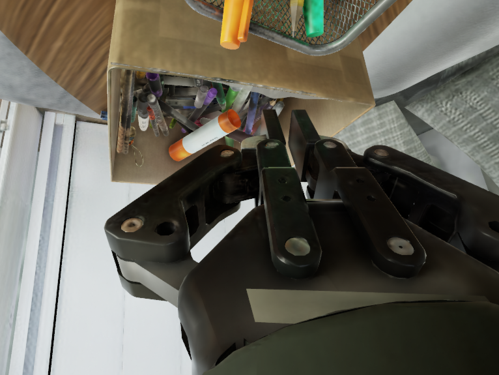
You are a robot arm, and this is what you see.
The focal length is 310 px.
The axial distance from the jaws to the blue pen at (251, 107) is 6.4 in.
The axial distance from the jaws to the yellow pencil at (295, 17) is 1.0 in.
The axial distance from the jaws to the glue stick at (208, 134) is 6.9 in.
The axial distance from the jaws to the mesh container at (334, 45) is 1.2 in.
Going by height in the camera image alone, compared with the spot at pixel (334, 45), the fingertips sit lower.
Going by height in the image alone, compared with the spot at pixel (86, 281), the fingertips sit higher.
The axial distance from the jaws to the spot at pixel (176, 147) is 7.7 in.
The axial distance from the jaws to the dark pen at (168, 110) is 6.2 in.
